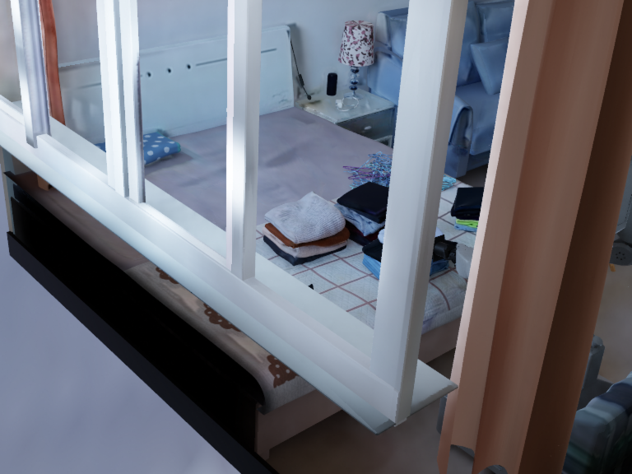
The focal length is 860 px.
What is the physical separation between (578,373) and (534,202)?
0.461 m

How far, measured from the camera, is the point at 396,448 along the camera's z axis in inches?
136.95

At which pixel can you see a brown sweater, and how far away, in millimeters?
[338,236], 3785 millimeters

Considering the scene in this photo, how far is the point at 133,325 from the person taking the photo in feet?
12.257

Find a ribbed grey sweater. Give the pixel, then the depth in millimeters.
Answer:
[315, 211], 3752 millimeters

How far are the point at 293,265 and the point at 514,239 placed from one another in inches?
64.53

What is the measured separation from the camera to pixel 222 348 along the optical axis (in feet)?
10.318

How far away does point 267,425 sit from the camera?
10.537 feet

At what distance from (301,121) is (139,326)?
195.5 centimetres

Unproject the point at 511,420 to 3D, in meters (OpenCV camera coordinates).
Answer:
(0.566, 0.531, 2.501)

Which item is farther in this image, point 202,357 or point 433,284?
point 433,284

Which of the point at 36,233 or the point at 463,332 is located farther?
the point at 36,233

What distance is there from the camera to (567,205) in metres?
2.117

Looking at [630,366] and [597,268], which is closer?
[597,268]

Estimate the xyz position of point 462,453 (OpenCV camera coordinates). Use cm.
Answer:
(59.2, 87.1, 348.0)

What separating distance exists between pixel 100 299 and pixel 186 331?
0.728 metres

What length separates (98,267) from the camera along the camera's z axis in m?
3.847

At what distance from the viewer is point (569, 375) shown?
2176 millimetres

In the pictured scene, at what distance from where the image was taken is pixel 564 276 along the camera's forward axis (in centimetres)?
194.2
